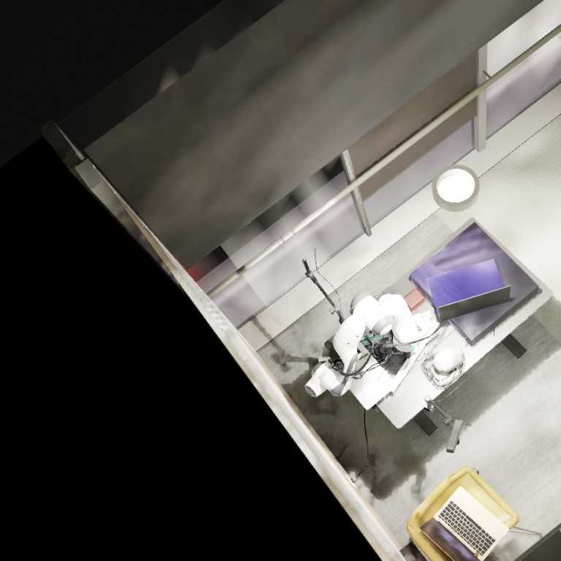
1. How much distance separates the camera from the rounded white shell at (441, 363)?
416 cm
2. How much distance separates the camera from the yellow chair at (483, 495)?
414 cm
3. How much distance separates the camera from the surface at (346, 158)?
461 cm
